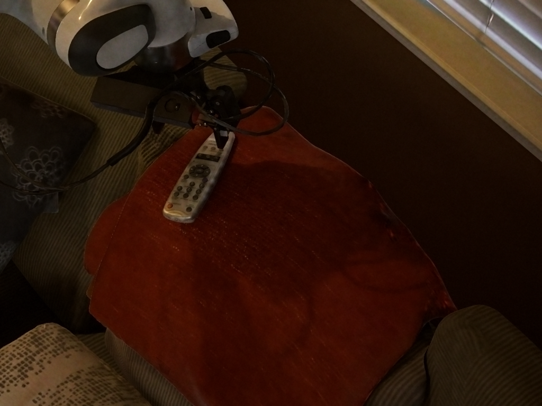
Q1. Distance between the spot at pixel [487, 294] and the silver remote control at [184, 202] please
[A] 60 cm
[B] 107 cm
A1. A

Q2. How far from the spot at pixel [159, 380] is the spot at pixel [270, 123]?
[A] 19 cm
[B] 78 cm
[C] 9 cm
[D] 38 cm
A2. D

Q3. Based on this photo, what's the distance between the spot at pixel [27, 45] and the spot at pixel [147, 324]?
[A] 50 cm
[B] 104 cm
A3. A

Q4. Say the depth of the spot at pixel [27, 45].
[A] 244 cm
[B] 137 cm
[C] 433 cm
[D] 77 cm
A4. A

